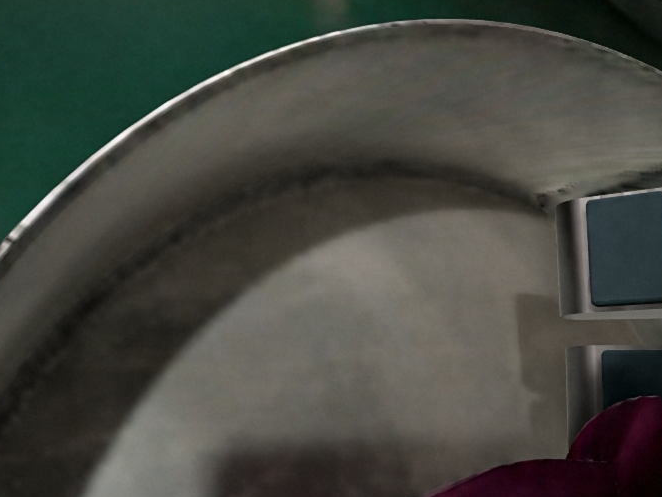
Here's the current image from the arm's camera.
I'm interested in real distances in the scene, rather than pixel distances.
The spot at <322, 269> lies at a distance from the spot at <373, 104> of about 4.1 cm.
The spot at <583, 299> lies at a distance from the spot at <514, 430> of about 4.7 cm.
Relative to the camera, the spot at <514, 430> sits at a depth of 16.7 cm.
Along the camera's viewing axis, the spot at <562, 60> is 14.6 cm out.
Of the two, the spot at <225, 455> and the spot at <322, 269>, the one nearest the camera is the spot at <225, 455>.
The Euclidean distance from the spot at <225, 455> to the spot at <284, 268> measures 4.4 cm.
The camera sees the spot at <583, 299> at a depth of 13.7 cm.
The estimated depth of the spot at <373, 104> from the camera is 14.8 cm.
